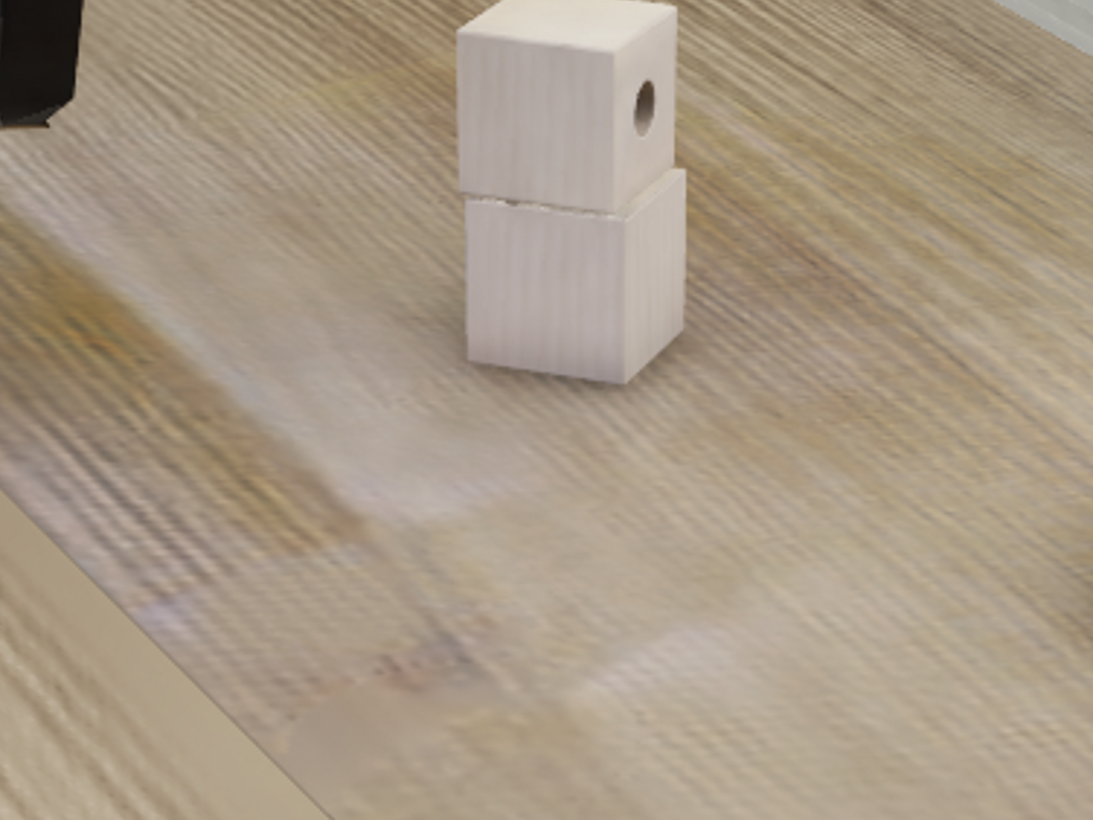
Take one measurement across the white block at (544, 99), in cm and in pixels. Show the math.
Physical size ≈ 3.9 cm
Edges: (456, 97), (674, 103)
Size in the image = √((674 − 456)² + (103 − 97)²) = 218 px
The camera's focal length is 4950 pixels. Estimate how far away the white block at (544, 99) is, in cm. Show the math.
Distance from the camera = focal length × physical size ÷ size in the image = 4950 × 3.9 ÷ 218 = 88.6 cm
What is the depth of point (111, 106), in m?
0.982
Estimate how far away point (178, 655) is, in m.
0.749
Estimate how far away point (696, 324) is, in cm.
87.9
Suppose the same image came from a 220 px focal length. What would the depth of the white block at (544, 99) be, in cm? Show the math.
Distance from the camera = focal length × physical size ÷ size in the image = 220 × 3.9 ÷ 218 = 3.9 cm
